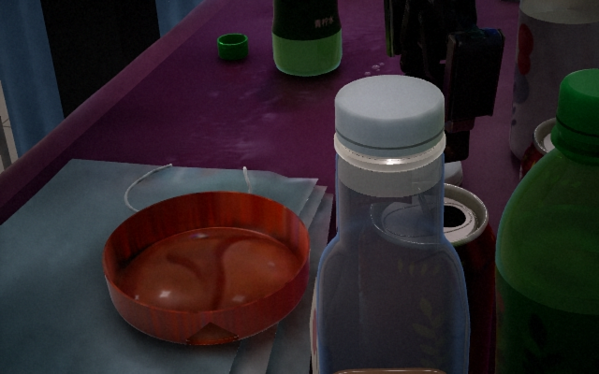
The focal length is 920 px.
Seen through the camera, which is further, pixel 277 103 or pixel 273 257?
pixel 277 103

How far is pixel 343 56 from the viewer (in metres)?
0.88

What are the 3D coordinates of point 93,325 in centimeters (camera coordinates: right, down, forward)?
(-11.6, 7.8, 51.8)

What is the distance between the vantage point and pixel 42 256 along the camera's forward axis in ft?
1.90

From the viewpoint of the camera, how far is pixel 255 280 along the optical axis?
52.9 cm

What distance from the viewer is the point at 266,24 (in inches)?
37.90

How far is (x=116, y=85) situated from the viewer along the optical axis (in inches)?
33.62

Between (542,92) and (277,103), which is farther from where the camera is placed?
(277,103)

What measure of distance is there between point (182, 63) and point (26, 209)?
293 mm

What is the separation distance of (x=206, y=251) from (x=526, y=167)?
0.633 ft

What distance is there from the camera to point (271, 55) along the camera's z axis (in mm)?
891

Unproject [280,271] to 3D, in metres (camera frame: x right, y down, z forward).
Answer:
(-0.011, 0.050, 0.539)

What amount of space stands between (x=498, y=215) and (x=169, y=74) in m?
0.37

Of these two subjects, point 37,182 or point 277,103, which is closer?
point 37,182

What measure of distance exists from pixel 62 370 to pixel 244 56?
0.46m

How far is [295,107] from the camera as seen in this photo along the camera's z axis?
0.79m

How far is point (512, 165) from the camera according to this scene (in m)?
0.69
